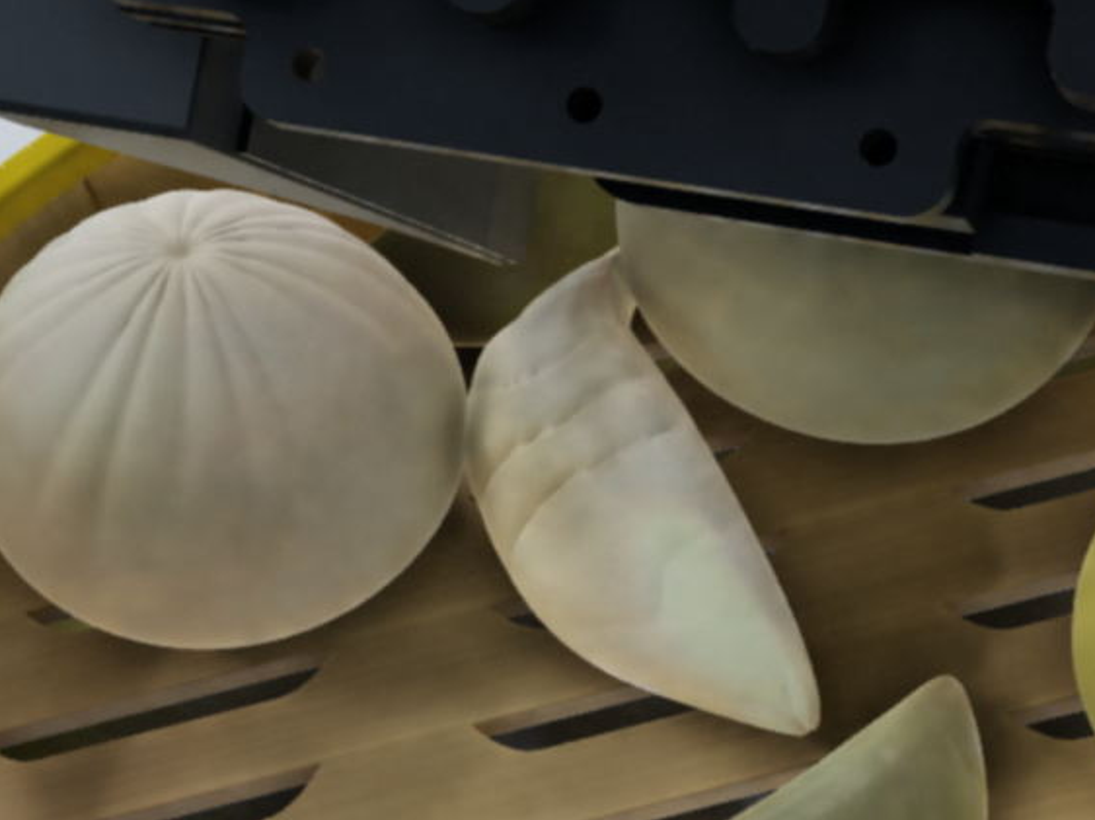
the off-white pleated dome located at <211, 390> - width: 5 cm
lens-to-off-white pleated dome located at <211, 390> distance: 24 cm
